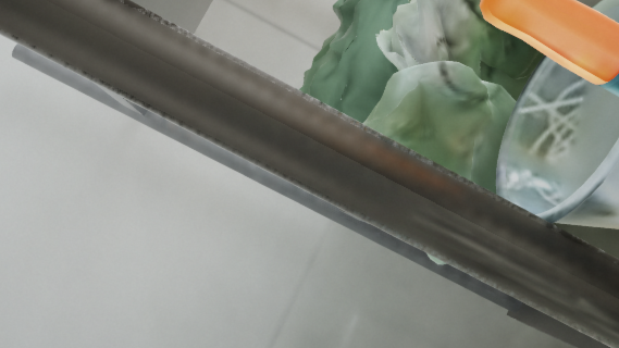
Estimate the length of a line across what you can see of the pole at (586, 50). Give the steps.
Actual span: about 3.1 cm
Opposite edges: (574, 72), (606, 16)
Apparent span = sqrt((606 - 574)^2 + (72 - 16)^2) = 64 px
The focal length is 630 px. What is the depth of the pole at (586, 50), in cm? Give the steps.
Depth = focal length * actual span / apparent span = 630 * 3.1 / 64 = 30.5 cm
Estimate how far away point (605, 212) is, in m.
0.370
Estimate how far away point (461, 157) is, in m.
0.494
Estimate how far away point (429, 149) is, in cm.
50.7
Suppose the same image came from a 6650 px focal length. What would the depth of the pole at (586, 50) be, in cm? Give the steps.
Depth = focal length * actual span / apparent span = 6650 * 3.1 / 64 = 322.1 cm
